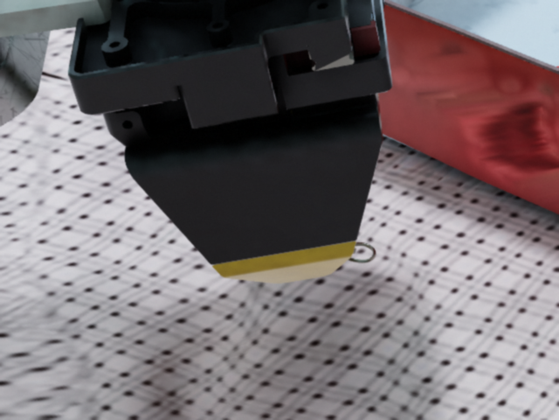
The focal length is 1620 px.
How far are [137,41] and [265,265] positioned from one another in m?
0.07

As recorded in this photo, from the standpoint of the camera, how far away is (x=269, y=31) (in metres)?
0.34

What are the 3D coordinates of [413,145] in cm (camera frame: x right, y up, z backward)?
(4.0, 1.9, -48.6)

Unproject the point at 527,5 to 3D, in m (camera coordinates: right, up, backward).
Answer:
(0.083, 0.068, -0.540)

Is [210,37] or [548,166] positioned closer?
[210,37]

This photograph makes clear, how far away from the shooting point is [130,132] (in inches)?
14.80

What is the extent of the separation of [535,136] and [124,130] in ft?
0.41

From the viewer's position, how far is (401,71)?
469mm

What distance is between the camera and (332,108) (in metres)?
0.37

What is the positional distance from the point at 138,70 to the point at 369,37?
5.0cm

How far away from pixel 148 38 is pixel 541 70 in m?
0.12

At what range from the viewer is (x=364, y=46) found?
0.35 meters

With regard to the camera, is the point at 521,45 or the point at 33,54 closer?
the point at 33,54

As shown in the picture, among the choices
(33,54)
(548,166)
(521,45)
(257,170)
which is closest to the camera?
(257,170)

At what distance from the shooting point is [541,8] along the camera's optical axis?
1.763 feet

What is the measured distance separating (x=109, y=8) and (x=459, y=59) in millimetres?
124

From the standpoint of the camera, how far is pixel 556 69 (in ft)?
1.39

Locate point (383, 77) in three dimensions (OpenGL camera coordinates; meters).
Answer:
(0.022, 0.028, -0.348)

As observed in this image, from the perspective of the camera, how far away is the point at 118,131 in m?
0.38

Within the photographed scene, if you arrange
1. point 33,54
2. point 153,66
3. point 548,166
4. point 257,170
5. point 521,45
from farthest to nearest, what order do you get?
point 521,45 > point 548,166 > point 33,54 > point 257,170 > point 153,66

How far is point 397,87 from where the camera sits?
47.5cm

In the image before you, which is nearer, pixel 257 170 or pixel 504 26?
pixel 257 170

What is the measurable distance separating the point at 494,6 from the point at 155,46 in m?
0.22
